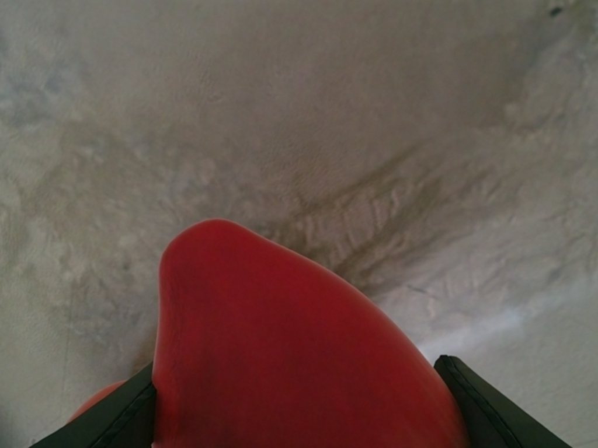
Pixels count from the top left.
(1) how far away is point (x=355, y=242) from point (x=368, y=92)
(in mm) Tell me briefly.
Solution: Just about 42 millimeters.
(2) For this image, determine the depth of point (x=246, y=334). (in mm) Tell me briefly.
Solution: Approximately 66 millimeters.
(3) distance from point (x=253, y=53) to point (x=514, y=19)? (in mm) Tell me briefly.
Solution: Just about 64 millimeters.
(4) Camera-to-point (x=514, y=19) range? (in mm) Tell me briefly.
Solution: It's about 97 millimeters away.
(5) How far is point (x=428, y=1) from where the picture was taken? (in mm) Tell me briefly.
Solution: It's about 98 millimeters away.
(6) Point (x=355, y=242) is how far from the camera? (in mm) Tell me briefly.
Solution: The camera is 120 millimeters from point (x=355, y=242).
(7) Kindly provide the distance between point (x=581, y=130) and point (x=428, y=1). (in mm) Tell me briefly.
Solution: Estimated: 50 millimeters.
